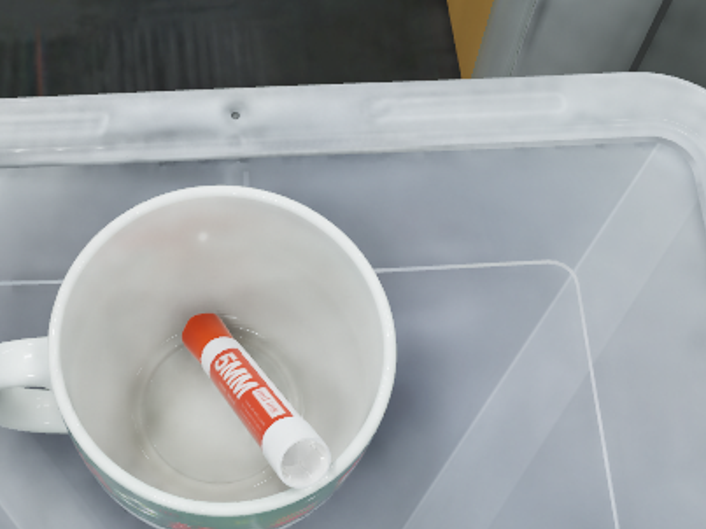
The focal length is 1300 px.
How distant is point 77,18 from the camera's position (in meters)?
1.311

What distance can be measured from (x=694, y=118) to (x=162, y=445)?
26.7cm

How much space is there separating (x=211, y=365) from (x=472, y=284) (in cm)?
12.7

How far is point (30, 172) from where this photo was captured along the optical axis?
556 mm

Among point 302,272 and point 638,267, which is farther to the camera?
point 638,267

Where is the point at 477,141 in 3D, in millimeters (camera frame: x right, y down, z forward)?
(53, -53, 572)

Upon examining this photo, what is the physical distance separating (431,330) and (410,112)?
0.096 meters

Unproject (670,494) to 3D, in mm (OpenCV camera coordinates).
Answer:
(120, 88, 523)

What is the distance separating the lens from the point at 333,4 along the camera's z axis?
1.337m

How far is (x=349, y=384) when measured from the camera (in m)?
0.507

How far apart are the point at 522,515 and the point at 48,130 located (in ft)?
0.832

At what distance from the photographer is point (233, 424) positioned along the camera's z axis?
0.516 m

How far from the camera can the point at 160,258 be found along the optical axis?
0.500 m

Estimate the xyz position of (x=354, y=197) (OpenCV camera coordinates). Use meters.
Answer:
(0.000, -0.029, 0.564)

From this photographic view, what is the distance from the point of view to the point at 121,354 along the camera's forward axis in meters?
0.512

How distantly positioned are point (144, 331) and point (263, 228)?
0.236 ft

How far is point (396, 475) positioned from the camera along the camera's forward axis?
52.3cm

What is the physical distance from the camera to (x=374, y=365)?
47.3cm

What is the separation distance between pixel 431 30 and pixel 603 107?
2.535 feet
